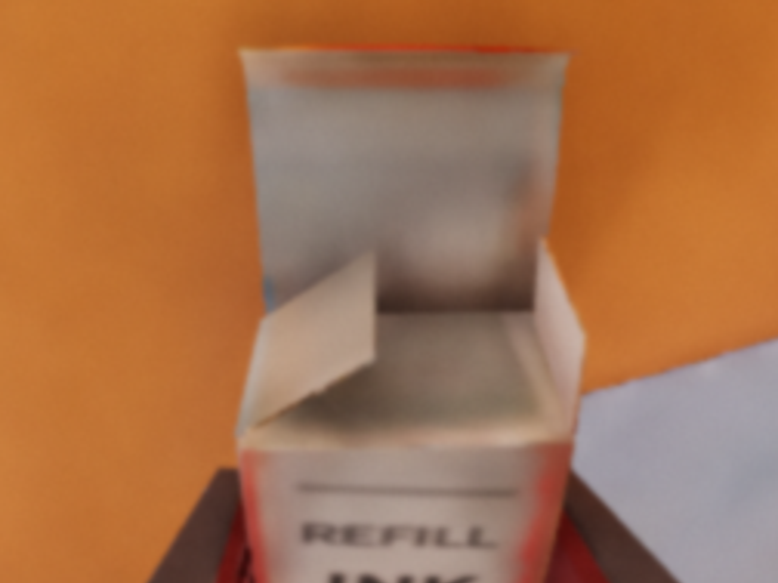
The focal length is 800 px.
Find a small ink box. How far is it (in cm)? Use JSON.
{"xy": [381, 529], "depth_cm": 9.6}
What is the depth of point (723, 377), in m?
0.182
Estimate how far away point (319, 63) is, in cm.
9.7
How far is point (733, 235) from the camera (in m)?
0.168
